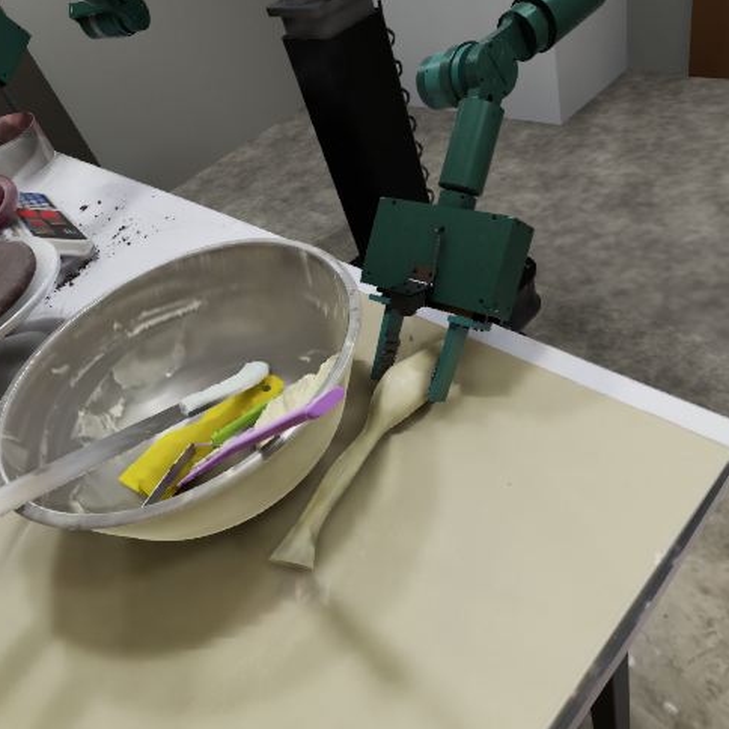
> At what distance from the camera does the purple spatula at x=311, y=408 appear in inches?
13.5 inches
> I need to know: is the silver cake turntable at x=3, y=357 nearer the camera than the long white-handled knife at x=195, y=407 is? Return a boolean.
False
> delta depth the surface at x=695, y=193 vs the surface at x=130, y=646 in inches?
60.6 inches
> Report the depth difference of the surface at x=5, y=401 with respect to the surface at x=669, y=570. Measure in inches.
6.2 inches
> which of the surface at x=683, y=265 and the surface at x=309, y=21 does the camera see from farther away
The surface at x=683, y=265
> Tell me how far into the scene the surface at x=288, y=509 sits, measured from the camera. Measure in inches.
22.7 inches
> How far is the purple spatula at x=311, y=408 from the long white-handled knife at x=195, y=407 in inches?
12.0 inches
